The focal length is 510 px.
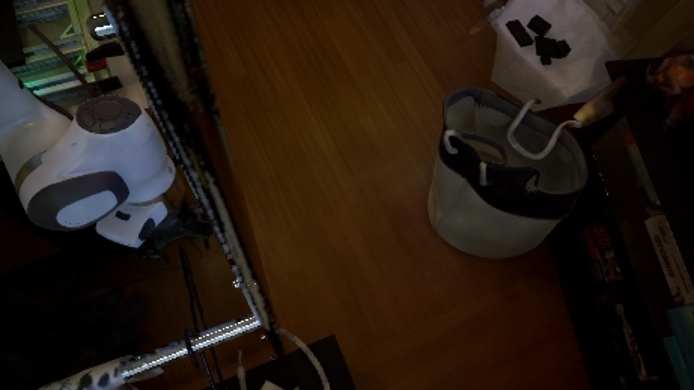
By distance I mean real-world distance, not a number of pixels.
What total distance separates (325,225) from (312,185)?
0.142 meters

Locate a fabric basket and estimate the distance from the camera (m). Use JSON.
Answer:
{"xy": [485, 188], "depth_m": 1.347}

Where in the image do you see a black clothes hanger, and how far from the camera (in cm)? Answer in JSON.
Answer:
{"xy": [185, 338], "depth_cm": 64.0}

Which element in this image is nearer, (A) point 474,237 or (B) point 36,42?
(B) point 36,42

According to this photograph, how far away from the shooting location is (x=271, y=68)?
72.94 inches

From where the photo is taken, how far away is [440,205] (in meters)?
1.555

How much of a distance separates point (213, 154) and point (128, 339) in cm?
128.9

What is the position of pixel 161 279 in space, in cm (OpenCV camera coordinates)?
(-54.9, 25.0, 152.9)

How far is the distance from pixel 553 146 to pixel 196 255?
3.534 ft

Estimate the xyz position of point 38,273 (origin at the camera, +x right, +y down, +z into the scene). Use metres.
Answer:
(-0.827, 0.210, 1.383)

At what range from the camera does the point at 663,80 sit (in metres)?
1.170

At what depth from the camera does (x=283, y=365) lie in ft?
3.390

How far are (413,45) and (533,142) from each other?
0.693 metres

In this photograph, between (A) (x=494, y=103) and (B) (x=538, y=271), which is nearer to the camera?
(A) (x=494, y=103)

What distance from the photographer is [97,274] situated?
1.520m

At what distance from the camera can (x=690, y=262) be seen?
42.76 inches

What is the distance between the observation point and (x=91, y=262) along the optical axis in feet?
4.611

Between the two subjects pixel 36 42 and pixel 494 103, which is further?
pixel 494 103

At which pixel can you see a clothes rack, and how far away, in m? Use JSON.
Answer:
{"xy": [170, 73], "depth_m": 0.167}

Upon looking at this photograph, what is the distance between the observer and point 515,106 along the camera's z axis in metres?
1.361
